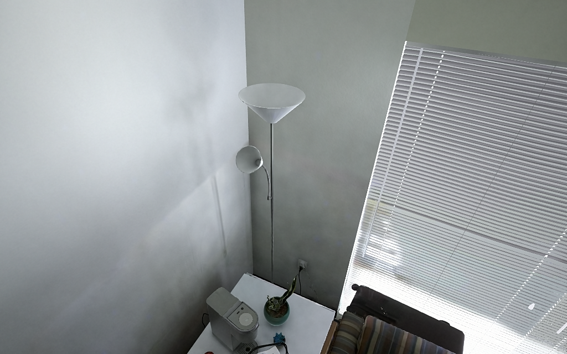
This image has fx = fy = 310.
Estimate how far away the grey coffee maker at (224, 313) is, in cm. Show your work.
True size ≈ 28.8 cm
Endpoints: (207, 298), (253, 340)
Apparent size = √((253 − 207)² + (340 − 298)²) = 62 px
Distance from the camera = focal length × true size ÷ apparent size = 310 × 28.8 ÷ 62 = 144.0 cm
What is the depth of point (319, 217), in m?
1.987
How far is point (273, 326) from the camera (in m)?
1.710
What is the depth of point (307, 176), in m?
1.860
